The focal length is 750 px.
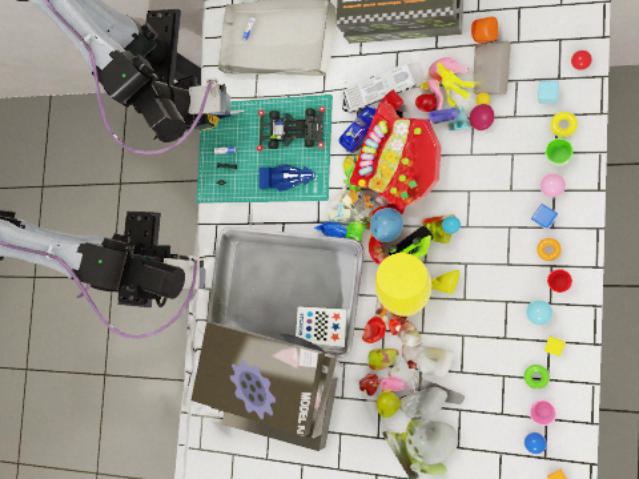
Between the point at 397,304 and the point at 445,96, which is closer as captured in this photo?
the point at 397,304

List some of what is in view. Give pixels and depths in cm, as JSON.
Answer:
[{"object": "green cutting mat", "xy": [236, 189], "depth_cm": 158.6}, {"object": "open grey cardboard box", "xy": [289, 27], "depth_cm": 158.4}, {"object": "red toy piano", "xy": [397, 153], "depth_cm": 141.1}, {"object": "toy carton", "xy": [249, 390], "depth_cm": 136.0}]

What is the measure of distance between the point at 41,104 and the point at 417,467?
202.0 cm

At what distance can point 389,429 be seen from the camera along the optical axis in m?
1.439

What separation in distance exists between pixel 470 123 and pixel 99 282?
2.425 ft

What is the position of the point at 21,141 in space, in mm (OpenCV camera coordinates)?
(-1105, -364, 2744)

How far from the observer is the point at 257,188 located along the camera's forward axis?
157.1cm

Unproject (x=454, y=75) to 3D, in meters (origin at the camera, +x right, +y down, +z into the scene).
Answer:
(0.258, -0.314, 1.448)

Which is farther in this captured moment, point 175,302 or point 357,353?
point 175,302

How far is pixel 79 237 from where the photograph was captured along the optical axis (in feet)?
4.731

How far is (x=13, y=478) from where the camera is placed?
2.613 metres

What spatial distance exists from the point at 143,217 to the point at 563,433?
3.123 feet

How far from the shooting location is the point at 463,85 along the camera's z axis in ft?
4.712

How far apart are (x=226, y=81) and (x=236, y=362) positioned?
0.622 m

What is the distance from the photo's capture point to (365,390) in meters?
1.449

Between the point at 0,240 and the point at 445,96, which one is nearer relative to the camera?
the point at 0,240

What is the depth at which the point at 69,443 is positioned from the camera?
255.3 cm

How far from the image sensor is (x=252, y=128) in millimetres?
1588
